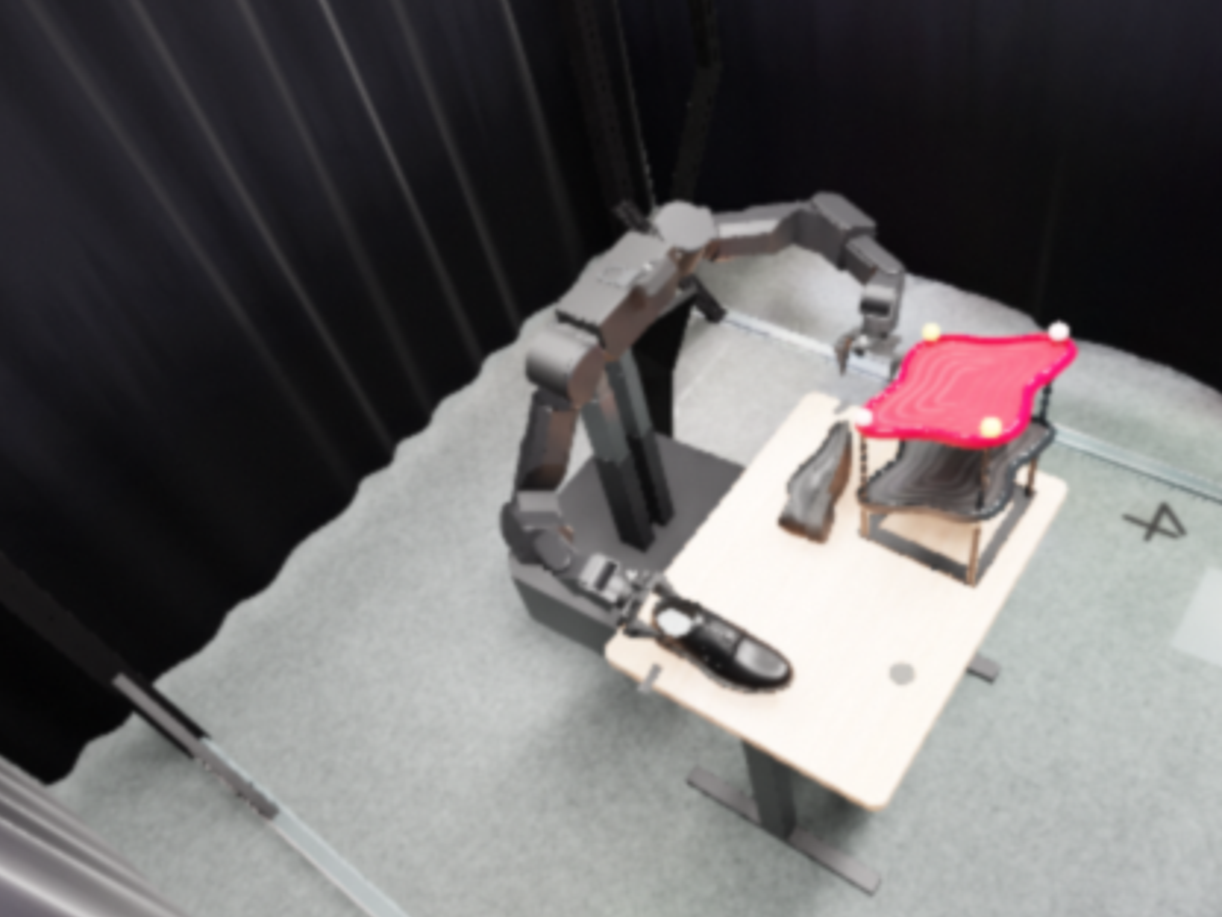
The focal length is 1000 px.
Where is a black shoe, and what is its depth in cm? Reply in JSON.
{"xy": [759, 662], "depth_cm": 175.7}
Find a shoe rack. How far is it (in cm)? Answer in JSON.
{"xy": [947, 465], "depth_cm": 188.4}
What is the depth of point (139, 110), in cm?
226.9
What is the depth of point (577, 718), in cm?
264.3
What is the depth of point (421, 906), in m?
2.398
